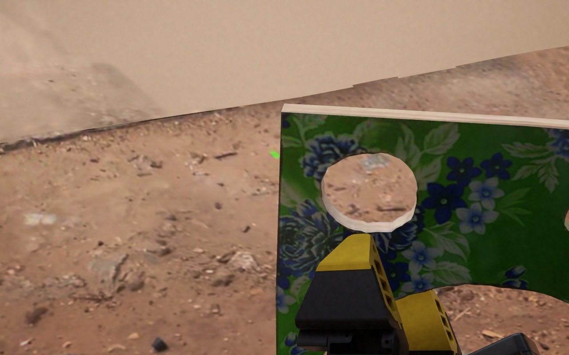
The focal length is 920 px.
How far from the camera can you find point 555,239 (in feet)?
1.90

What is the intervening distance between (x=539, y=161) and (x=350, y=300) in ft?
0.46

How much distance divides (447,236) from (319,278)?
9.5 centimetres

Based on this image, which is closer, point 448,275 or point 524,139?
point 524,139

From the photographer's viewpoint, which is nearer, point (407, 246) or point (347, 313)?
point (347, 313)

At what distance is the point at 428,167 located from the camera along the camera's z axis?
1.868ft

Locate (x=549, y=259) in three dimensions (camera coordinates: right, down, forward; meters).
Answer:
(0.169, 0.052, 0.588)

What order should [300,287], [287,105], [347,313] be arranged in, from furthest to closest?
[300,287]
[287,105]
[347,313]

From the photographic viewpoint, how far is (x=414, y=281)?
2.012 ft

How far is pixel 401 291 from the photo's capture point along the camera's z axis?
2.032 feet

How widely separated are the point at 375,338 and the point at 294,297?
110 millimetres

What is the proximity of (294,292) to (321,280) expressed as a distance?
8.5 cm

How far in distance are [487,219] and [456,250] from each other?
0.100ft

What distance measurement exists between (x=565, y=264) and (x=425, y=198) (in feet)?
0.33

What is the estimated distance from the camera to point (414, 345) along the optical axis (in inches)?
25.13

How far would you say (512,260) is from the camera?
0.59 metres

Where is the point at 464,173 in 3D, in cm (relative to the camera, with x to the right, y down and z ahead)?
(11.1, -0.2, 56.7)

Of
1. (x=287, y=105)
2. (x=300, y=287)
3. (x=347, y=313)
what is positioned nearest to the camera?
(x=347, y=313)

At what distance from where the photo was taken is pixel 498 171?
0.56m

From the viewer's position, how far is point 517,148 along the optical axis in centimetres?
55.3

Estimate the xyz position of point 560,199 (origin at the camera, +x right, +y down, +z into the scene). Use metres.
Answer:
(0.169, 0.013, 0.566)

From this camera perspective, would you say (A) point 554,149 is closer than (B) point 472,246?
Yes

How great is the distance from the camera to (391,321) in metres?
0.53
